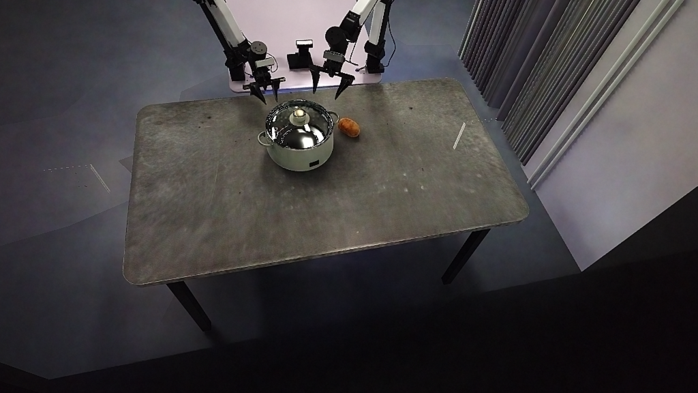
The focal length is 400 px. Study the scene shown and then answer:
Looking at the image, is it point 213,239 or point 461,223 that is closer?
point 213,239

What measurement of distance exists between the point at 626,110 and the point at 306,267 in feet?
5.408

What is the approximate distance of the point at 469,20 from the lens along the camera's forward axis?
287.8 cm

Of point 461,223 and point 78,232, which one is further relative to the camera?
point 78,232

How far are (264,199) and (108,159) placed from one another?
148.8 cm

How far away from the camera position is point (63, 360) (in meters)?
1.743

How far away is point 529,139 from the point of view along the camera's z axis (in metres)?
2.436

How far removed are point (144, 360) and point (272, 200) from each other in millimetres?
1015

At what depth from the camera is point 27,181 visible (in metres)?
2.234

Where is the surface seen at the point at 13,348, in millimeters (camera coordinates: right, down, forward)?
(-1461, 663, 1753)

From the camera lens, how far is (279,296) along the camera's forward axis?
1975 millimetres

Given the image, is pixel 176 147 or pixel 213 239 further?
pixel 176 147

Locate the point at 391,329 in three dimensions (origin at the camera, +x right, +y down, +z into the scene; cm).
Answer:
(20.3, 63.7, 192.5)

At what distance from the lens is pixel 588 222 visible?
2081 mm

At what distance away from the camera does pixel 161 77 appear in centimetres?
278.1

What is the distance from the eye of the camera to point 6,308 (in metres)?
1.845

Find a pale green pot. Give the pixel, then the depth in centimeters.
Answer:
(322, 151), 141.3 centimeters

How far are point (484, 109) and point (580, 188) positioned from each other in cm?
97.2

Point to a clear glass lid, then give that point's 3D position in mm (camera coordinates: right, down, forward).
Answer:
(288, 121), at (-208, -257, 1389)
